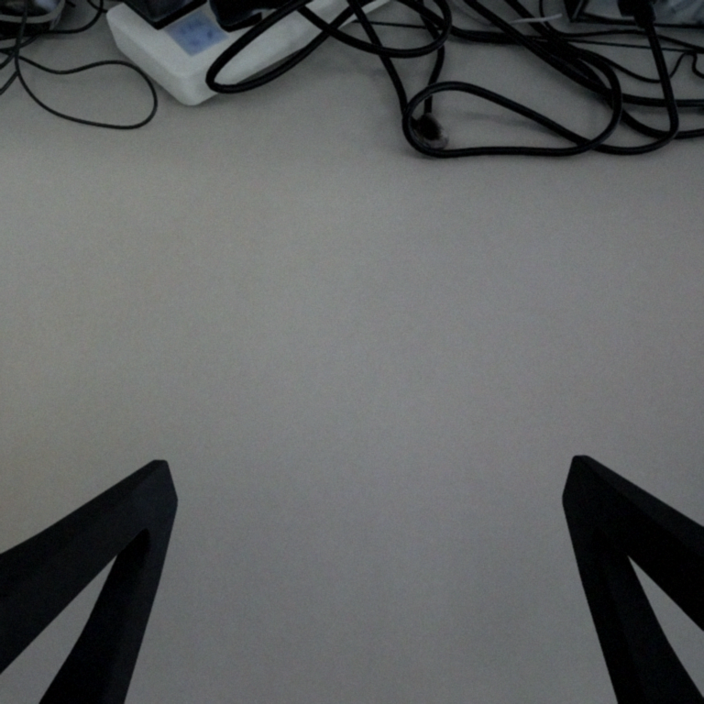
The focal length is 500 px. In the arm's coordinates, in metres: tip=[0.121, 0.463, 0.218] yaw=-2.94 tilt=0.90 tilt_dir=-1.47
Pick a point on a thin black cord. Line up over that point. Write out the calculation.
Thin black cord: pixel (5, 49)
Going straight down, the gripper lands at: (331, 513)
Offset right in the picture ≈ -0.244 m
Offset up in the picture ≈ 0.320 m
Picture right, in the arm's axes = (cos(yaw), sin(yaw)) = (cos(-2.94), sin(-2.94)) = (-0.980, -0.200)
Picture up, in the arm's axes = (-sin(yaw), cos(yaw)) = (0.200, -0.980)
Move = offset right * picture right + offset up * picture up = -0.244 * (-0.980, -0.200) + 0.320 * (0.200, -0.980) = (0.303, -0.265) m
Target = tip + move = (0.121, 0.463) + (0.303, -0.265) = (0.424, 0.198) m
Distance to move = sqrt(0.303^2 + (-0.265)^2) = 0.403 m
Already lined up (within 0.02 m)? 0.403 >= 0.02, so no
